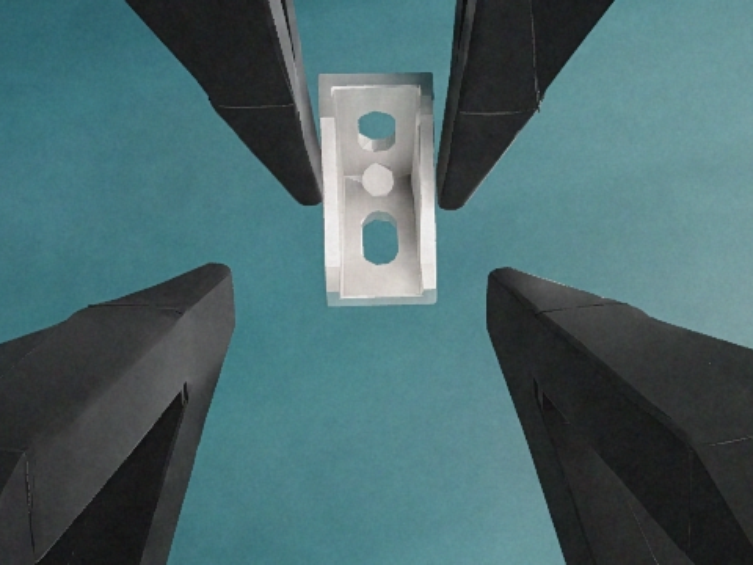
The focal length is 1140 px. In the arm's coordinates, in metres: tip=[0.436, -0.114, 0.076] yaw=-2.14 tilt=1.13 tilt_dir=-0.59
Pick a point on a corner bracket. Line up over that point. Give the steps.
Corner bracket: pixel (400, 165)
Spot straight below the gripper: (348, 532)
Offset right in the picture ≈ 0.008 m
Offset up in the picture ≈ 0.039 m
Picture right, in the arm's axes = (cos(yaw), sin(yaw)) = (cos(-2.14), sin(-2.14)) = (-0.539, -0.842)
Picture up, in the arm's axes = (-sin(yaw), cos(yaw)) = (0.842, -0.539)
Move = offset right × picture right + offset up × picture up = 0.008 × (-0.539, -0.842) + 0.039 × (0.842, -0.539) = (0.029, -0.028) m
Goal = tip + move = (0.436, -0.114) + (0.029, -0.028) = (0.465, -0.142) m
Length of the move = √(0.029² + (-0.028)²) = 0.040 m
Lined up before the move (within 0.02 m)? 0.040 ≥ 0.02, so no
